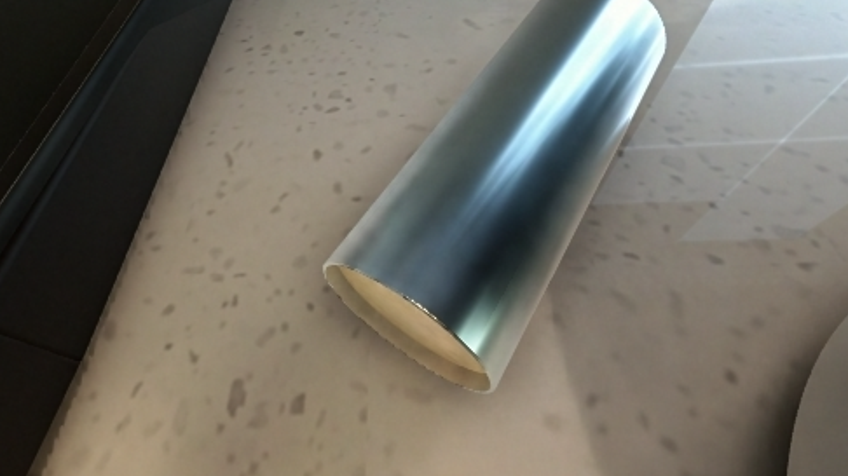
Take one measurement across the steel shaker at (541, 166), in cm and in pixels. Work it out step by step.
Physical span ≈ 8.2 cm
Opposite edges: (387, 340), (664, 29)
Span in the image = sqrt((664 - 387)^2 + (340 - 29)^2) = 416 px
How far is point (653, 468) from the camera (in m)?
0.063
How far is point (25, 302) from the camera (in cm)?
7.0
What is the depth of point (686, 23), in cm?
12.3
